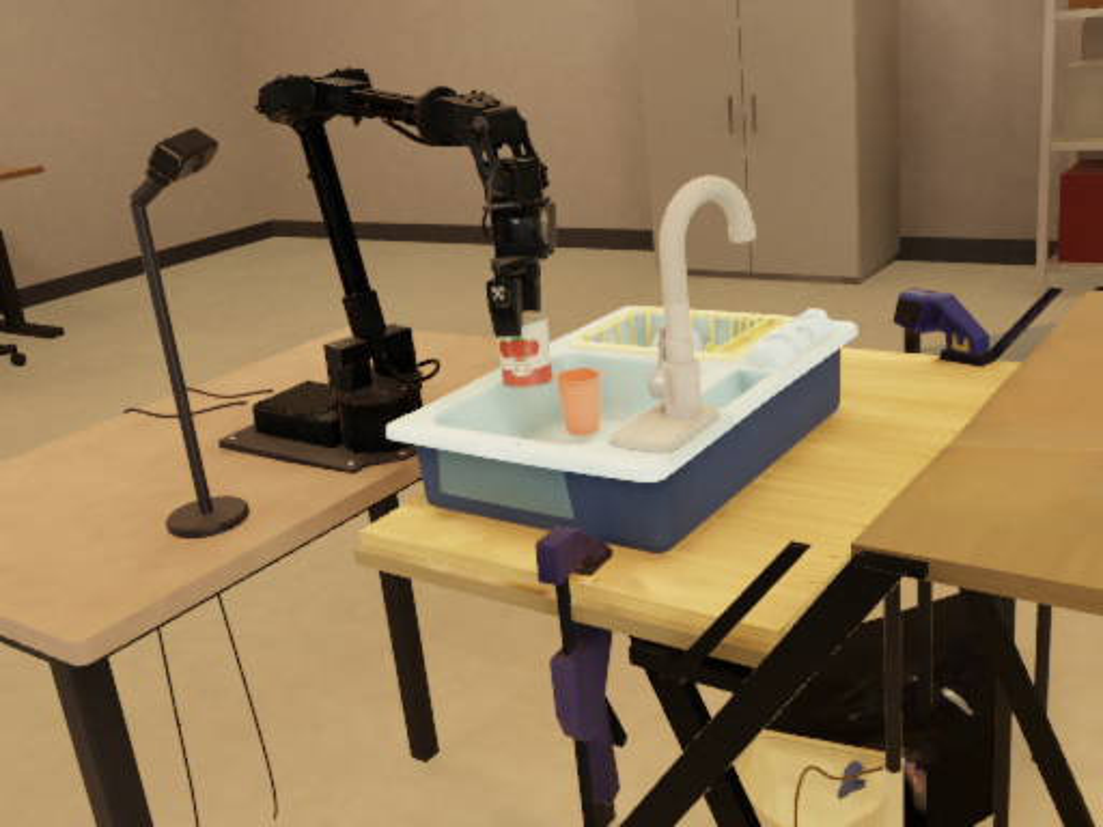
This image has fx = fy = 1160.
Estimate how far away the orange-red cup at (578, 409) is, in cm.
110.7
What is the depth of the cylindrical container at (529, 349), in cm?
101.8
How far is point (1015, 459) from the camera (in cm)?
78.1
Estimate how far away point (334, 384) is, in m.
1.193
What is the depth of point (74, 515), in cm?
113.9
